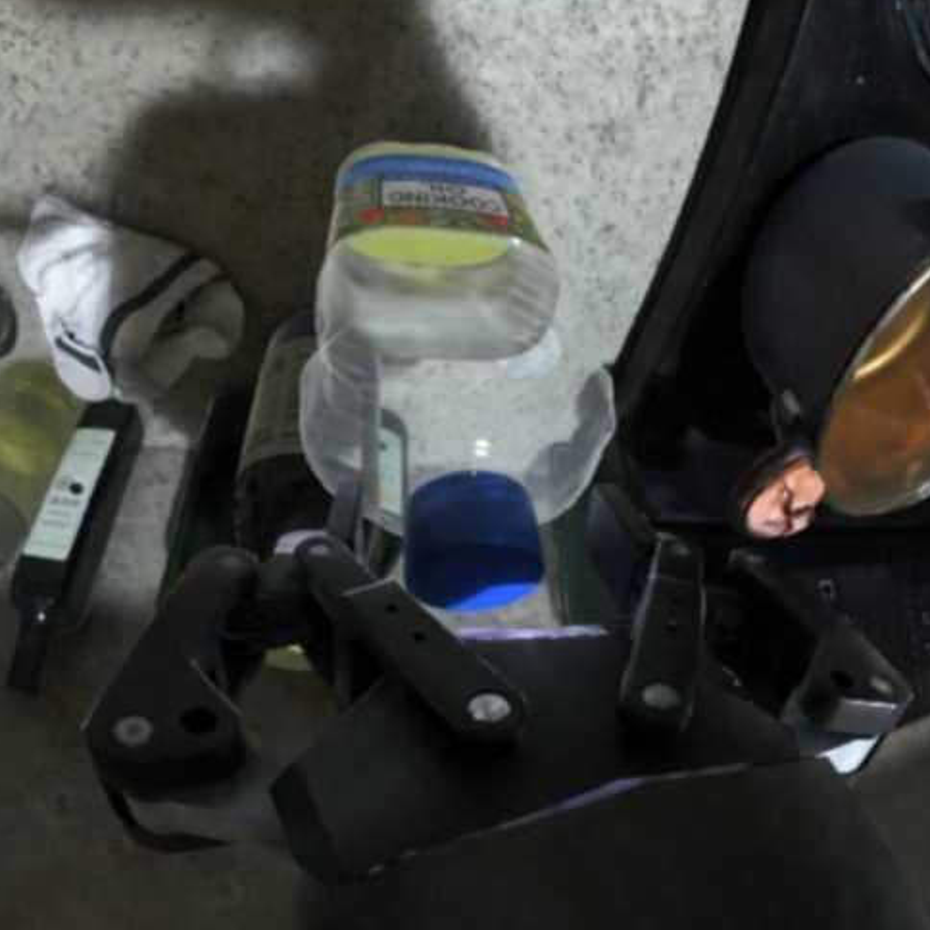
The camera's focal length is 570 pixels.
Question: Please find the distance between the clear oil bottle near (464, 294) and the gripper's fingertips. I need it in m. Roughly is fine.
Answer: 0.08m

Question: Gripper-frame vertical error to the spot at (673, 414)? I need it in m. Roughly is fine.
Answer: down: 0.05m

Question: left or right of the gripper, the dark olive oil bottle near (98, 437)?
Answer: left

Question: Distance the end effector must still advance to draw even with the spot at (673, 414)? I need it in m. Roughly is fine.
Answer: 0.25m

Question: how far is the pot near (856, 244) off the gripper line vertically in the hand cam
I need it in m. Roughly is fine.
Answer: up: 0.10m

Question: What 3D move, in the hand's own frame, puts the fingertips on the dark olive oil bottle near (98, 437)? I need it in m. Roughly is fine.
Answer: left: 0.27m, down: 0.07m, forward: 0.27m

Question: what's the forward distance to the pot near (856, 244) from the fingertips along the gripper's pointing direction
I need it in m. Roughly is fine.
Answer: 0.08m

